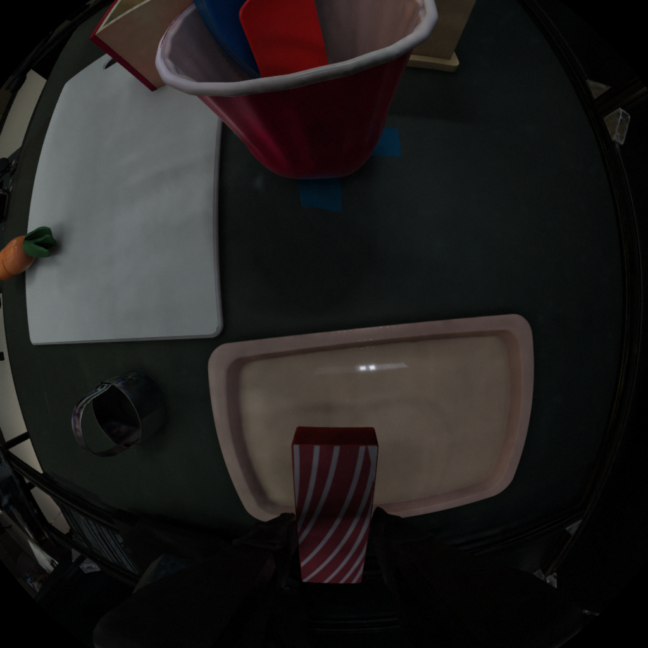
Measured point to point, the metal biscuit cutter at (123, 431) and the point at (209, 542) are 11.4 cm apart.
The point at (485, 439) and the point at (418, 164) are 19.8 cm apart.
Between the point at (485, 439) and the point at (45, 355), the nearer to the camera turns out to be the point at (485, 439).
The point at (549, 186) appears at a camera distance of 14.4 cm.
